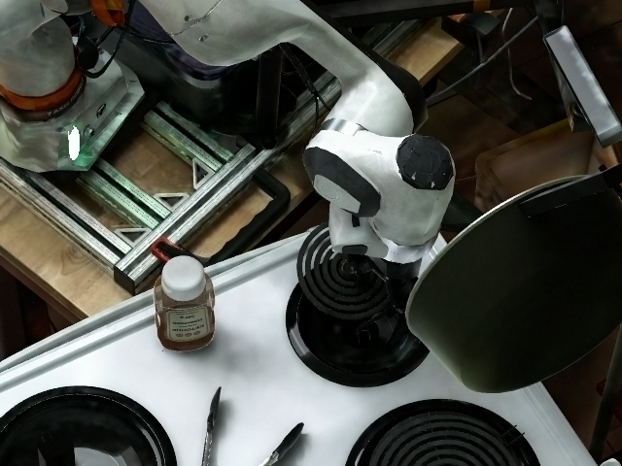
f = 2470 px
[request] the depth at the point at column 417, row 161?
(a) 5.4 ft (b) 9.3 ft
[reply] b
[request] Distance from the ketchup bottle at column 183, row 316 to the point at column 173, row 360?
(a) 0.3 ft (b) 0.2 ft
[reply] a
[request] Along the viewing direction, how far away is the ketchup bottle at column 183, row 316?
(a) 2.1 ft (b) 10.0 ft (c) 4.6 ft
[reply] b
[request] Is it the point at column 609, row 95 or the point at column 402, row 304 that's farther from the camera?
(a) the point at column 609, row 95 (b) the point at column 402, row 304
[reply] a
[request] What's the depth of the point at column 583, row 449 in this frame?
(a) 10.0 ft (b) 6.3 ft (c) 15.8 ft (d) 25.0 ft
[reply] a
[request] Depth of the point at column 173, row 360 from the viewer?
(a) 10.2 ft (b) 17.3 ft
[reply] a
